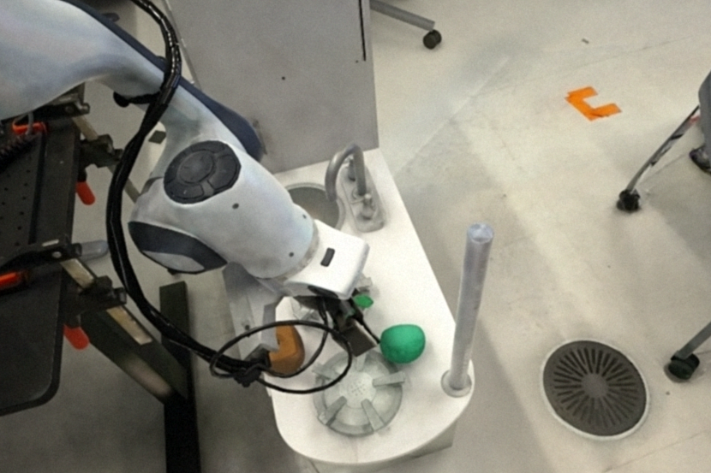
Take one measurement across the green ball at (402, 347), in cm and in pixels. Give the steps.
True span ≈ 5.8 cm
Edges: (402, 324), (402, 364)
Span in pixels = 364 - 324 = 40 px
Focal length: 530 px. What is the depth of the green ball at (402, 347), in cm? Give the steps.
Distance from the camera = focal length · true span / span in pixels = 530 · 5.8 / 40 = 76.8 cm
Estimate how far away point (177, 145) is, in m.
0.54
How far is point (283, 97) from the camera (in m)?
0.92
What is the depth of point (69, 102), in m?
0.74
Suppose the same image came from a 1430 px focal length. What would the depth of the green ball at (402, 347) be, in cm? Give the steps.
Distance from the camera = focal length · true span / span in pixels = 1430 · 5.8 / 40 = 207.3 cm
